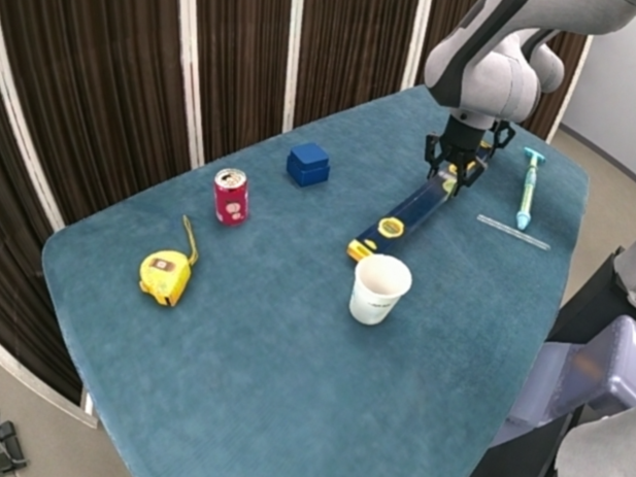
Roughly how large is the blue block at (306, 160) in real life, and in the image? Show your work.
Real size ≈ 8.2 cm
Edge pixels: (303, 144), (312, 185)
Apparent size = √((312 - 303)² + (185 - 144)²) = 42 px
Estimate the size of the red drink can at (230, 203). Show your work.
Real size ≈ 9.3 cm
Edge pixels: (230, 168), (230, 225)
Apparent size = 225 - 168 = 57 px
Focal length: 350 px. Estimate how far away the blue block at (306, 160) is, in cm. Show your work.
Depth = focal length · real size / apparent size = 350 · 8.2 / 42 = 68.3 cm
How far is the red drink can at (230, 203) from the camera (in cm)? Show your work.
Depth = focal length · real size / apparent size = 350 · 9.3 / 57 = 57.1 cm
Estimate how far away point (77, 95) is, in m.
0.703
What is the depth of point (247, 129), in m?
1.238
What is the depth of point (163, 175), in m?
1.025
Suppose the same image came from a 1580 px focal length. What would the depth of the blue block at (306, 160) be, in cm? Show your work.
Depth = focal length · real size / apparent size = 1580 · 8.2 / 42 = 308.5 cm
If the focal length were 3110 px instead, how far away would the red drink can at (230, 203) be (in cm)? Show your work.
Depth = focal length · real size / apparent size = 3110 · 9.3 / 57 = 507.4 cm
